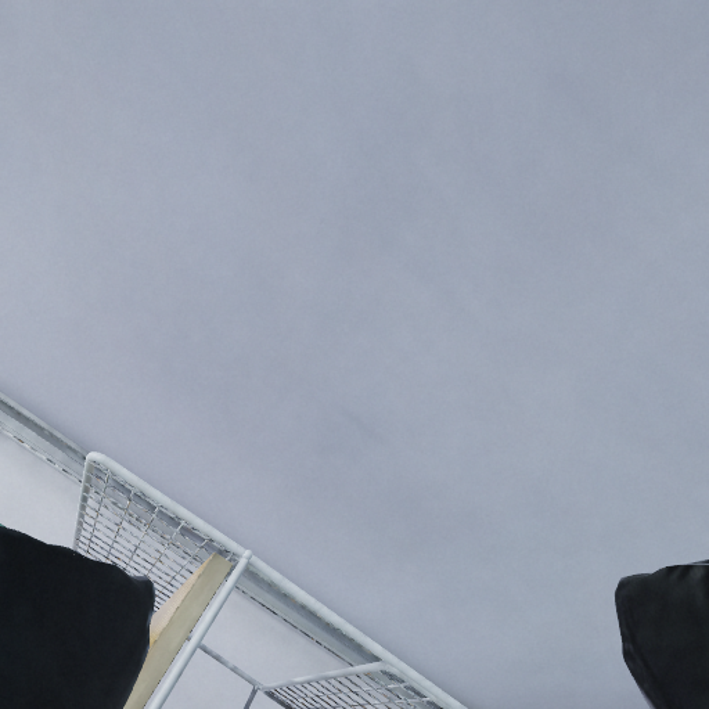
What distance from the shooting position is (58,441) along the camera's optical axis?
511mm

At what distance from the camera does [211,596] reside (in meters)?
0.191

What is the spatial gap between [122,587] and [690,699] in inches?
3.19

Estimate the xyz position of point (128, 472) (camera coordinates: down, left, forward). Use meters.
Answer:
(0.049, 0.094, 0.198)

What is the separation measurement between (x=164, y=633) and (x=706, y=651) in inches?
6.96

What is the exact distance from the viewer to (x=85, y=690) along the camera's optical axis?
6.2 centimetres

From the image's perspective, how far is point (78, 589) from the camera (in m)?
0.060

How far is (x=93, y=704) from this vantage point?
63mm

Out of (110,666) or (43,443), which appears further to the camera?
(43,443)

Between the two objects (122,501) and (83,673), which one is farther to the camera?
(122,501)

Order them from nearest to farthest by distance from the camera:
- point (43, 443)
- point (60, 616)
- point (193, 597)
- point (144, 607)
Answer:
1. point (60, 616)
2. point (144, 607)
3. point (193, 597)
4. point (43, 443)

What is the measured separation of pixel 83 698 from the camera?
6.1 cm

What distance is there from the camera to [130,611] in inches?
2.88

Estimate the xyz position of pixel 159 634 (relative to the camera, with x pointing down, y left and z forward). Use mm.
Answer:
(104, 72, 176)

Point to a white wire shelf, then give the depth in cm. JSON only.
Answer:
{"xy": [169, 503], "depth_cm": 19.9}

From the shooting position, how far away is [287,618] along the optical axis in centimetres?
51.9

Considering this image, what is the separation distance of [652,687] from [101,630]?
0.081 metres
